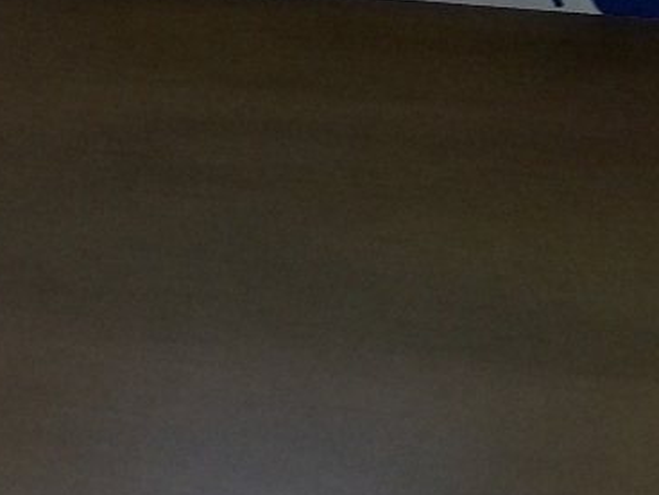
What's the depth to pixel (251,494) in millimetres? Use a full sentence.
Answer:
The distance between the camera and pixel (251,494) comes out to 269 mm.
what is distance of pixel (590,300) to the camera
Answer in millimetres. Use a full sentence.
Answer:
In this image, the depth of pixel (590,300) is roughly 290 mm.
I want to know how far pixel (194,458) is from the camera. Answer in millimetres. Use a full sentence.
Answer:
Relative to the camera, pixel (194,458) sits at a depth of 275 mm.
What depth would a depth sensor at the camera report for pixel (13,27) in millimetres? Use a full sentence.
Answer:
The depth of pixel (13,27) is 357 mm.
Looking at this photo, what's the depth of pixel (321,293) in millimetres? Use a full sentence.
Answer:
Measured from the camera, pixel (321,293) is 297 mm away.
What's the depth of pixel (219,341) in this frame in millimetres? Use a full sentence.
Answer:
In camera coordinates, pixel (219,341) has a depth of 291 mm.
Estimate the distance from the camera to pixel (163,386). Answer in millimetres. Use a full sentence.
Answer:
The z-distance from the camera to pixel (163,386) is 286 mm.
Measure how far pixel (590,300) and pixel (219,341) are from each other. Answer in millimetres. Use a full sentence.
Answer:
The real-world distance between pixel (590,300) and pixel (219,341) is approximately 119 mm.
